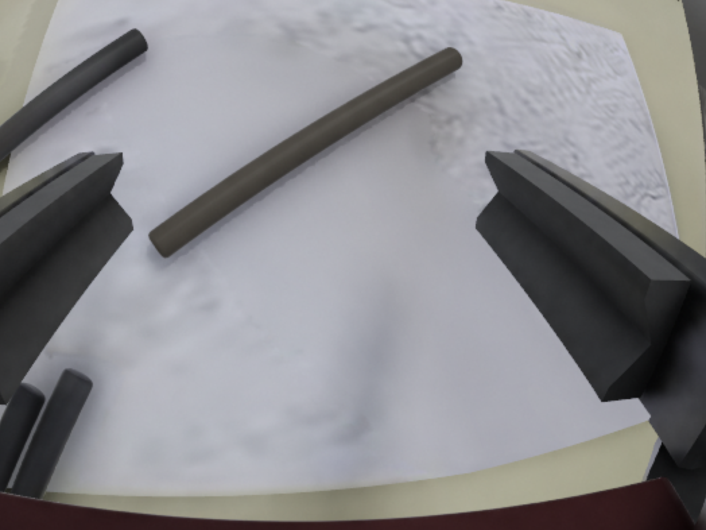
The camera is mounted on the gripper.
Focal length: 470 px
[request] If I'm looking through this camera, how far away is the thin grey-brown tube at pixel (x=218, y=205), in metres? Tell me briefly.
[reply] The thin grey-brown tube at pixel (x=218, y=205) is at a depth of 0.141 metres.
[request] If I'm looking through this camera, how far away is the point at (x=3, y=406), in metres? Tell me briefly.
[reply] The point at (x=3, y=406) is at a depth of 0.121 metres.
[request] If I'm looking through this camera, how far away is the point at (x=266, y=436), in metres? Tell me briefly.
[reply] The point at (x=266, y=436) is at a depth of 0.137 metres.
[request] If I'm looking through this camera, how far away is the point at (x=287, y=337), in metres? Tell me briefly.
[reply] The point at (x=287, y=337) is at a depth of 0.145 metres.
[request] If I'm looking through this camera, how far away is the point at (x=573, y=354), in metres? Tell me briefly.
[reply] The point at (x=573, y=354) is at a depth of 0.066 metres.
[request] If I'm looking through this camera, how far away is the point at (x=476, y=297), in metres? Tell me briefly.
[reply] The point at (x=476, y=297) is at a depth of 0.161 metres.
